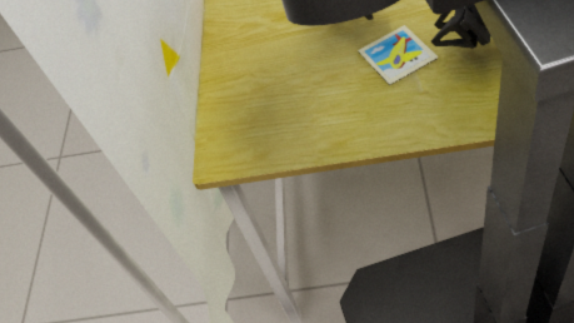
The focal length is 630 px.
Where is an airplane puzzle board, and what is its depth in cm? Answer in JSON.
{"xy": [409, 33], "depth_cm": 122.9}
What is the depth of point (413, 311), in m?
1.40
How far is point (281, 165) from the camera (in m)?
1.09
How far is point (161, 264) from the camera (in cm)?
186.0
